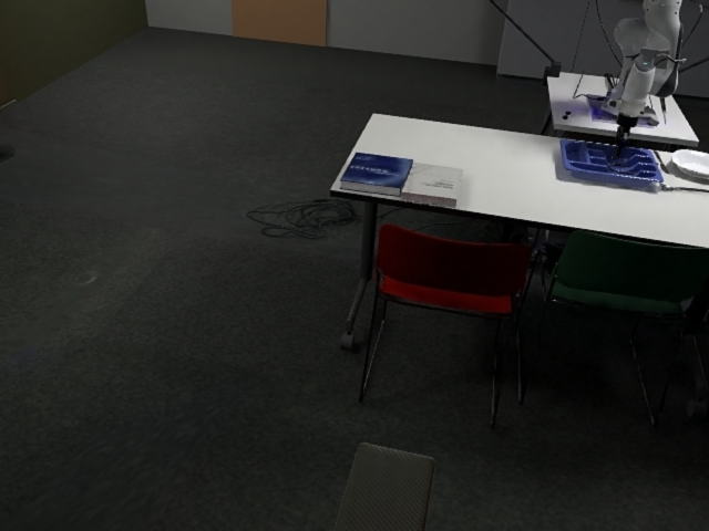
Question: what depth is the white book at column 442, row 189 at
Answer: Approx. 2.12 m.

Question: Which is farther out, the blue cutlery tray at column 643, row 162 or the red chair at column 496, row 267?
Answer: The blue cutlery tray.

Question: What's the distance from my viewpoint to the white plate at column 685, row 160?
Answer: Approx. 2.47 m.

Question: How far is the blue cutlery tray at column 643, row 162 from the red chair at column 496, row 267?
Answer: Approx. 0.90 m.

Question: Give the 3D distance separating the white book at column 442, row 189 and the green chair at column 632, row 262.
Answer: Approx. 0.64 m.

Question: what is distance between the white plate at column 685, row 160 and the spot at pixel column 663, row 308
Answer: Approx. 0.67 m.

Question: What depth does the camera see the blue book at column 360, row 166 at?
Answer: Approx. 2.23 m.

